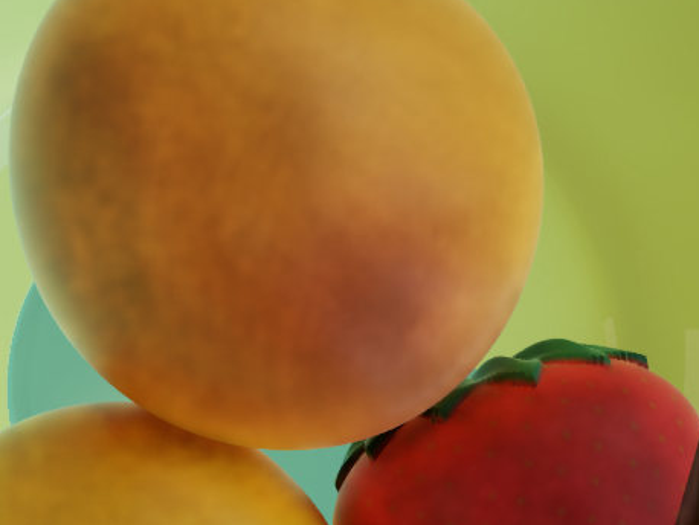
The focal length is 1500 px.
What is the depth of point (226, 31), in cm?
13.9
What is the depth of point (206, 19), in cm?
14.0
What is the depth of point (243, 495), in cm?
16.2
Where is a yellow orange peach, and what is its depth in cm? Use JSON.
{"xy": [293, 240], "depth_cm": 13.8}
